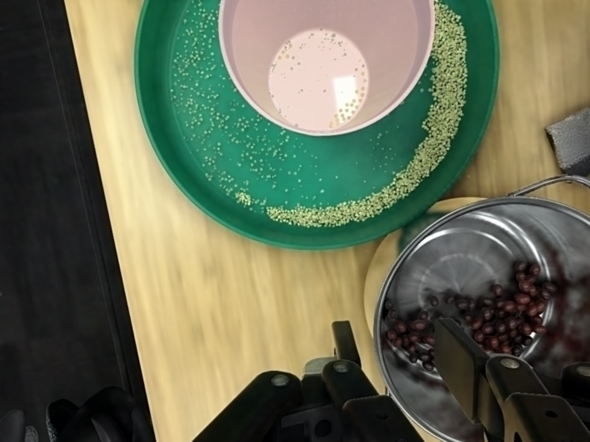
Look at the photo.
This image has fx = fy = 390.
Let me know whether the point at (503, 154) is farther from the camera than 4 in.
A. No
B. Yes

B

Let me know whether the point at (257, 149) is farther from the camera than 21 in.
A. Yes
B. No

B

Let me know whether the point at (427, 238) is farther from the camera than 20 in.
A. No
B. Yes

A

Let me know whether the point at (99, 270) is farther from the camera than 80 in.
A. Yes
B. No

B

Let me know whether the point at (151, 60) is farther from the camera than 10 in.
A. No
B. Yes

A

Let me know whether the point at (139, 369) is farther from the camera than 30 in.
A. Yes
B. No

A

